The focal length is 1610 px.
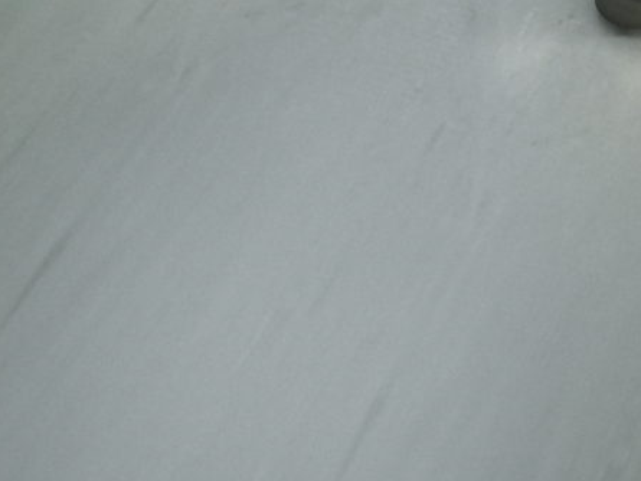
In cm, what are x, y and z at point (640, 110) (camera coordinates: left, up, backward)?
(-18.5, 7.5, -93.2)

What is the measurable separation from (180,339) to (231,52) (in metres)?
0.192

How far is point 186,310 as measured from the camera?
82.0 centimetres

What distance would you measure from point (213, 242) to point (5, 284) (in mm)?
109

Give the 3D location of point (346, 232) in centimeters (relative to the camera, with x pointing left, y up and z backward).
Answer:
(-1.4, 0.4, -85.9)

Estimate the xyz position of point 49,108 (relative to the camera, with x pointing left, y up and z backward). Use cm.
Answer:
(14.8, 7.2, -88.1)

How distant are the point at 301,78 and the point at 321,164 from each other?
61 millimetres

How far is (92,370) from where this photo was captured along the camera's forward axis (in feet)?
2.606

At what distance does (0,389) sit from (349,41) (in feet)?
0.971

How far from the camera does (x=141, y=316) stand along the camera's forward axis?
0.815 m

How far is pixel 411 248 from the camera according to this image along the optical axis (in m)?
0.858

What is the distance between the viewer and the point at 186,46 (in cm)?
91.7

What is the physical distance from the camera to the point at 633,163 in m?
0.909

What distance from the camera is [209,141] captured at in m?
0.882

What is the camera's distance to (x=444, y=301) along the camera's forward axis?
0.842 m

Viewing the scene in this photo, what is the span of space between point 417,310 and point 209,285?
0.108 m

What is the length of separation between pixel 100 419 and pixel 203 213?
0.132 m

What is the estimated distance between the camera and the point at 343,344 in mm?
820
